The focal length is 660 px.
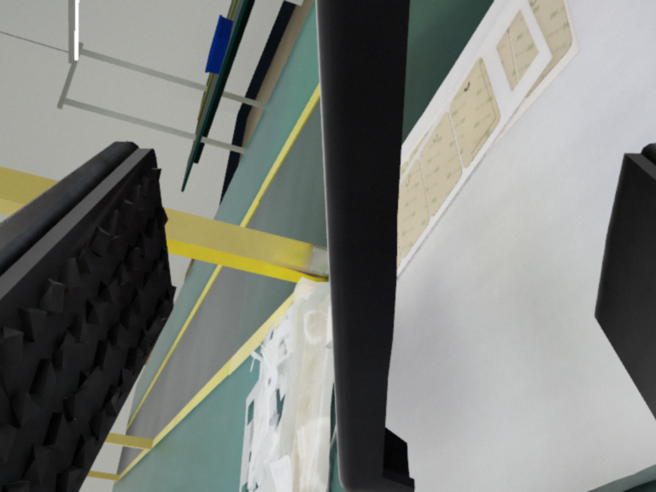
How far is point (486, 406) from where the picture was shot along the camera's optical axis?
409 millimetres

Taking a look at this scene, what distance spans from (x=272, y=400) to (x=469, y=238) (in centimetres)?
54.6

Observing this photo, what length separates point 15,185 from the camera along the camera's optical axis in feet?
2.507

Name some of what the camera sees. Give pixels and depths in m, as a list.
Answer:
- black phone case (348, 41): 0.051 m

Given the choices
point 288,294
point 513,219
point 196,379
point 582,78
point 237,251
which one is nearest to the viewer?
point 582,78

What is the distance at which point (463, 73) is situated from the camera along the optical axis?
1.801 feet

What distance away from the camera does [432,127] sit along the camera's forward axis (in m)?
0.576

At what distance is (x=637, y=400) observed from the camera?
298 millimetres

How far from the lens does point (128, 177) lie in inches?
3.12

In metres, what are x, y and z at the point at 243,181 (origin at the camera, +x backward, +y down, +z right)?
(-1.974, -0.192, -0.253)

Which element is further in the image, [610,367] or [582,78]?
[582,78]

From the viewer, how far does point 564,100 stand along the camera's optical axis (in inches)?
15.77

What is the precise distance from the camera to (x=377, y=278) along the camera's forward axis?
71 millimetres

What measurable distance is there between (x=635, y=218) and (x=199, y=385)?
184.4 centimetres

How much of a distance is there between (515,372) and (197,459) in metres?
1.293

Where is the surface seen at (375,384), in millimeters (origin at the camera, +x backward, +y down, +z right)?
(-86, 18, 6)

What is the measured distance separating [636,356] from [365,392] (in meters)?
0.033

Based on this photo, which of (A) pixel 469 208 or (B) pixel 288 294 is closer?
(A) pixel 469 208
